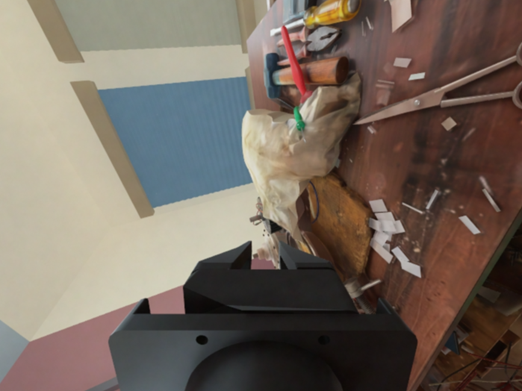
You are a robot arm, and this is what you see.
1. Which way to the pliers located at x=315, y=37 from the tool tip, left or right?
right
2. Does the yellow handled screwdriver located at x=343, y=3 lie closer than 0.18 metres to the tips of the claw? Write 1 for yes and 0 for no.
0
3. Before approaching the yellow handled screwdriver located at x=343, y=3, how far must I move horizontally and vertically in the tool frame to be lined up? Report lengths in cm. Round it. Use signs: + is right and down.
(+10, -26)
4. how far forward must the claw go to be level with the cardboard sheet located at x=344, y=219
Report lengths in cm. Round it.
18
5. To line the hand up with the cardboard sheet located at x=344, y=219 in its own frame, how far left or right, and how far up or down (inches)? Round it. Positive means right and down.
(+6, +2)
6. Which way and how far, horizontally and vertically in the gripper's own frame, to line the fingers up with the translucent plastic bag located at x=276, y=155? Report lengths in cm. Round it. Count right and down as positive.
(+2, -7)
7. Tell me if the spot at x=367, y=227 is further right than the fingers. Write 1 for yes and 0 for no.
1
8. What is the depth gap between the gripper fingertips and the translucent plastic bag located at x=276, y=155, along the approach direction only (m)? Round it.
0.22
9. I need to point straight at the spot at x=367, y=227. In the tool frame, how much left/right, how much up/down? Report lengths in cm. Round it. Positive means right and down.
(+17, +4)
